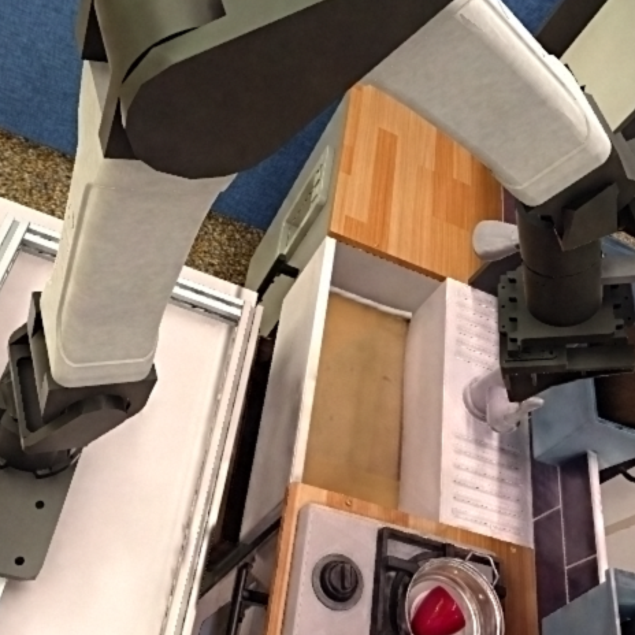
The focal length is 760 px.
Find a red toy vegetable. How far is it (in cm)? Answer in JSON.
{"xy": [439, 604], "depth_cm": 63.7}
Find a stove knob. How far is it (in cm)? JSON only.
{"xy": [344, 580], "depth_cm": 64.7}
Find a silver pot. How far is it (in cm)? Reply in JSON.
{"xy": [481, 634], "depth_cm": 67.7}
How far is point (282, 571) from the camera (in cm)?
66.3
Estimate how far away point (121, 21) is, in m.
0.258
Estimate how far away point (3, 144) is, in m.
1.389
